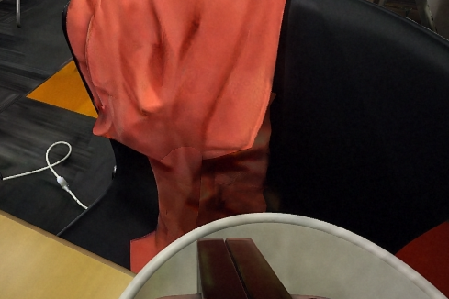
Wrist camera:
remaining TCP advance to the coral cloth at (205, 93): 0.234 m.
